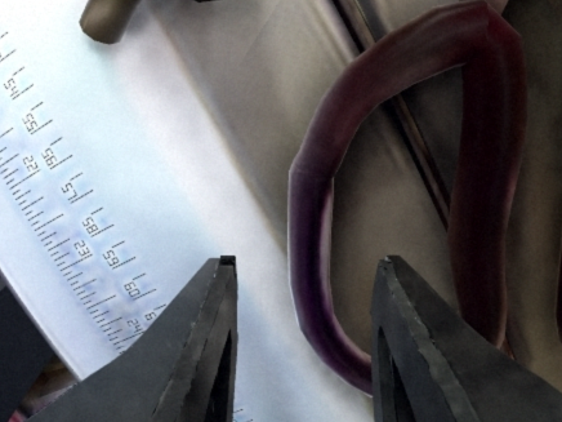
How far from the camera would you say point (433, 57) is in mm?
99

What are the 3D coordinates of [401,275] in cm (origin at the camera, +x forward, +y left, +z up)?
(8.7, -2.1, -1.1)

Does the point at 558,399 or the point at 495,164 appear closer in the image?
the point at 558,399

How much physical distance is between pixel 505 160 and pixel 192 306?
7.5 centimetres

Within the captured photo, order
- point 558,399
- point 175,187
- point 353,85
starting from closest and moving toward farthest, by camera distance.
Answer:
point 558,399 < point 353,85 < point 175,187

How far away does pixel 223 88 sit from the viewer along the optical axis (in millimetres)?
114

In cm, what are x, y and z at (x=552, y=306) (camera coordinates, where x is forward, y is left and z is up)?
(13.4, -7.9, -3.0)

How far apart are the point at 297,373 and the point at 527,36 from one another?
0.357 feet

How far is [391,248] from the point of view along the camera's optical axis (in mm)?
127

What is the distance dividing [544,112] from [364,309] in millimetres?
69

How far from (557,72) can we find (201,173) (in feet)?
0.305

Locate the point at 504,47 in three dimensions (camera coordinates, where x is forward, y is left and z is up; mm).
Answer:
(98, -48, 34)

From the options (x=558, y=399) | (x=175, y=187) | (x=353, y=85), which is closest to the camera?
(x=558, y=399)

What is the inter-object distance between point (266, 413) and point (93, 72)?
4.22 inches

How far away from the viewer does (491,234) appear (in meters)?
0.112

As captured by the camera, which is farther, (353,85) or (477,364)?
(353,85)

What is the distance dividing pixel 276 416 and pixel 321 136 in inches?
3.48

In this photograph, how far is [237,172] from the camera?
0.121 metres

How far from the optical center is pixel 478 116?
0.344 feet

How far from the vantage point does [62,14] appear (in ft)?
0.356

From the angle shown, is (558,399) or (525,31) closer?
(558,399)

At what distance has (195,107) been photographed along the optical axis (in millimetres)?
116

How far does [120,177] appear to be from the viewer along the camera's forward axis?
0.400 feet
